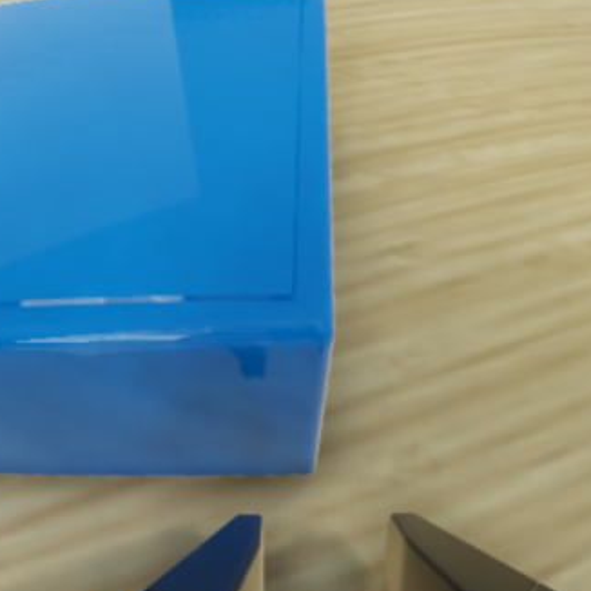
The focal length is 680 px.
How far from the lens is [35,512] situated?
4.61 inches

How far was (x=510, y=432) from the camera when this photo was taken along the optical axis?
0.424ft

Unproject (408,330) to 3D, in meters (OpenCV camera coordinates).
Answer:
(0.024, 0.007, 0.144)

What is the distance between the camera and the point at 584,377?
0.452ft

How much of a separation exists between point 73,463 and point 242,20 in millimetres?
98

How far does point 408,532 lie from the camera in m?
0.09

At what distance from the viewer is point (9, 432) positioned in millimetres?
108

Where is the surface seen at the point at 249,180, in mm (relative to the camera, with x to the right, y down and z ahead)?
(-7, -18, 107)

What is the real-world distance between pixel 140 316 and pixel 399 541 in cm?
4.9

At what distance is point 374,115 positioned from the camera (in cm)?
19.2

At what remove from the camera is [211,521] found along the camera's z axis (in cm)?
11.7

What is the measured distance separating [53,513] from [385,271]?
0.09 m

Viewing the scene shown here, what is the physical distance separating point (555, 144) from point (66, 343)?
0.510 feet

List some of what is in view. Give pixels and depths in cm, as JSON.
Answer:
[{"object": "blue bin", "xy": [9, 167], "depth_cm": 11.0}]

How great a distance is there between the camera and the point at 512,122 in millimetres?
194
